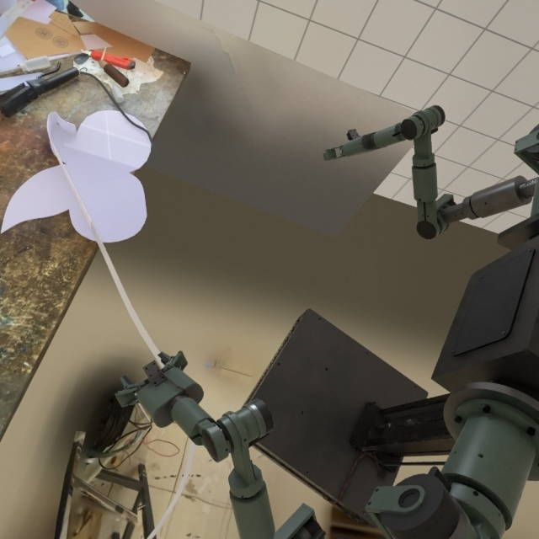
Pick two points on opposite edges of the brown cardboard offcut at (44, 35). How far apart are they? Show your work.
Actual span ≈ 21.8 cm
Endpoints: (9, 41), (76, 30)
Span in pixels = sqrt((76 - 9)^2 + (41 - 30)^2) = 68 px
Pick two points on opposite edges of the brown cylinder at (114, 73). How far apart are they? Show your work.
Actual span ≈ 12.2 cm
Endpoints: (99, 60), (127, 85)
Span in pixels = sqrt((127 - 99)^2 + (85 - 60)^2) = 38 px
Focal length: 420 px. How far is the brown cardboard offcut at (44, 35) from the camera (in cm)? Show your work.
Distance = focal length * actual span / span in pixels = 420 * 21.8 / 68 = 134.6 cm
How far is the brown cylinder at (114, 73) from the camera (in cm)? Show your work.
Distance = focal length * actual span / span in pixels = 420 * 12.2 / 38 = 134.8 cm
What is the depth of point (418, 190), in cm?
113.8
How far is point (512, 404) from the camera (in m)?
0.583
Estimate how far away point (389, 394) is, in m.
1.605
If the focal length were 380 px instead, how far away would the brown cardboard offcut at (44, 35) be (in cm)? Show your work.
Distance = focal length * actual span / span in pixels = 380 * 21.8 / 68 = 121.8 cm
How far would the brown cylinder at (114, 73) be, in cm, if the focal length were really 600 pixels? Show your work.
Distance = focal length * actual span / span in pixels = 600 * 12.2 / 38 = 192.6 cm
